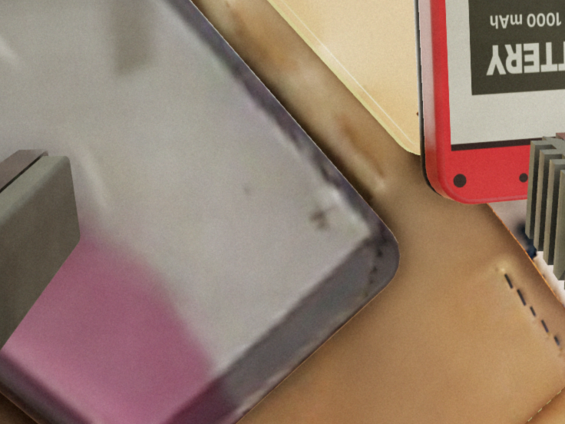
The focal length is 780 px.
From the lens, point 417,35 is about 15.2 cm away.
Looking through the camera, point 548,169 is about 8.8 cm away.
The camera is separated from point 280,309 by 15.9 cm.
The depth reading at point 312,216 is 15.6 cm.
